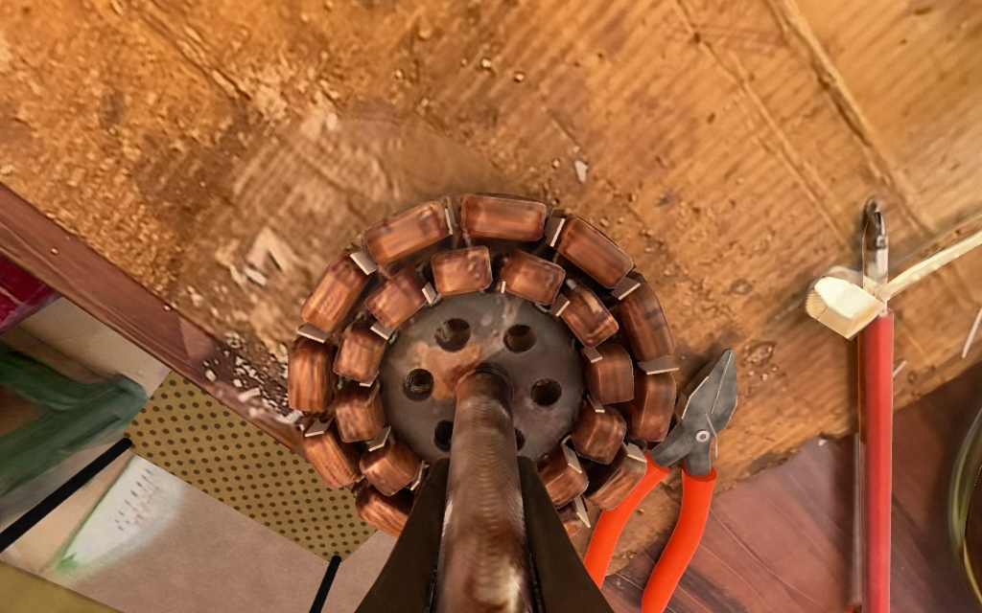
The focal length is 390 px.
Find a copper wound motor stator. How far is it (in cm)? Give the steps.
Pixel: (374, 389)
Opposite edges: (323, 272), (620, 503)
Apparent size = √((620 - 323)² + (503 - 272)²) = 376 px
True size ≈ 12.4 cm
Distance from the camera = focal length · true size / apparent size = 390 · 12.4 / 376 = 12.9 cm
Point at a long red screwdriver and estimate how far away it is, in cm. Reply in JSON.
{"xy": [876, 529], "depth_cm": 20.6}
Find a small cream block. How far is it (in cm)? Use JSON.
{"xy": [842, 296], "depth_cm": 16.2}
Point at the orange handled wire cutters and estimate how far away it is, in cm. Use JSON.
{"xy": [706, 401], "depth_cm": 17.9}
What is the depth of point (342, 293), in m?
0.117
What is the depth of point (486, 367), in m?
0.127
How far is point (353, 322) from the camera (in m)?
0.123
